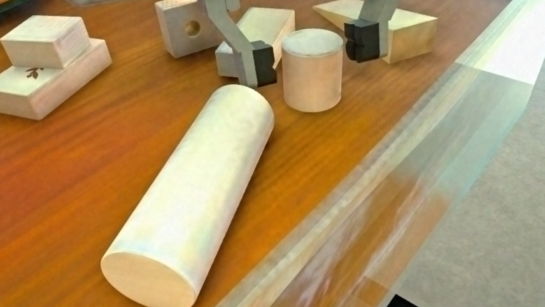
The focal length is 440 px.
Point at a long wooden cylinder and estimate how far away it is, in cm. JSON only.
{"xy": [174, 210], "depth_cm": 13.2}
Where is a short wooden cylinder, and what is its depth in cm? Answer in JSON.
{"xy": [307, 62], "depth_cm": 19.9}
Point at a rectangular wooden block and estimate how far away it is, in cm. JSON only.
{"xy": [26, 41], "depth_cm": 22.0}
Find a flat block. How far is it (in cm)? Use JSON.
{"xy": [18, 86], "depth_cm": 21.8}
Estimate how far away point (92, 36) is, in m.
0.291
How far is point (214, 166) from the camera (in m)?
0.149
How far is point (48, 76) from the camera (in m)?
0.224
